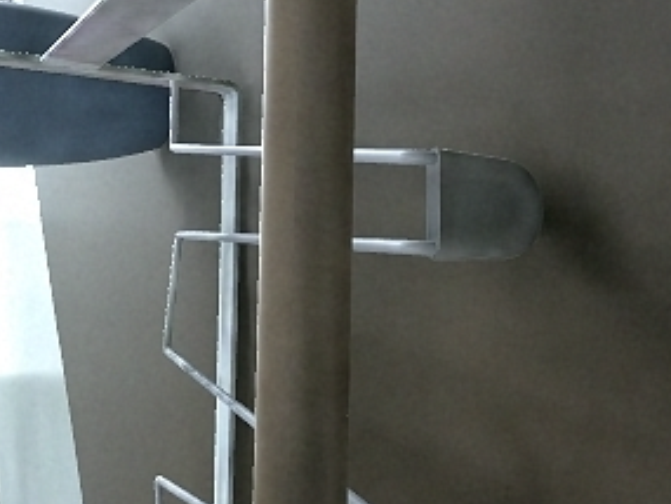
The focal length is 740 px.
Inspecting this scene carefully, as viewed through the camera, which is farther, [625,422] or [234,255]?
[234,255]

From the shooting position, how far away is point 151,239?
1.243 ft

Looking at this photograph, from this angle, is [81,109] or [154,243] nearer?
[81,109]

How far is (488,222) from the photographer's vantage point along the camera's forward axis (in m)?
0.142

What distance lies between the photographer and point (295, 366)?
0.100 m

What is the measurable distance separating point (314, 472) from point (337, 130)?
46 mm

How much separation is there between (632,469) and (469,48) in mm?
90

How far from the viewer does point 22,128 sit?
0.300m

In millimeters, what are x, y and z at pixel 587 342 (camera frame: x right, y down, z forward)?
(45, 16, 142)

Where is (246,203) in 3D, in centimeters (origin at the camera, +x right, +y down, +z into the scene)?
(-3.4, -1.8, 27.3)

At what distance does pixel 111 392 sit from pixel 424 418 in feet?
1.042

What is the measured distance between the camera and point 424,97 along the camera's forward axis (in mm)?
180

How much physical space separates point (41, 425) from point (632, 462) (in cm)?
68.7

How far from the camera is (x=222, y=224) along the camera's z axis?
28.0cm

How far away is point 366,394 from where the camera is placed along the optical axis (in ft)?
0.673

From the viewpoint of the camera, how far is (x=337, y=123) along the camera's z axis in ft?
0.332
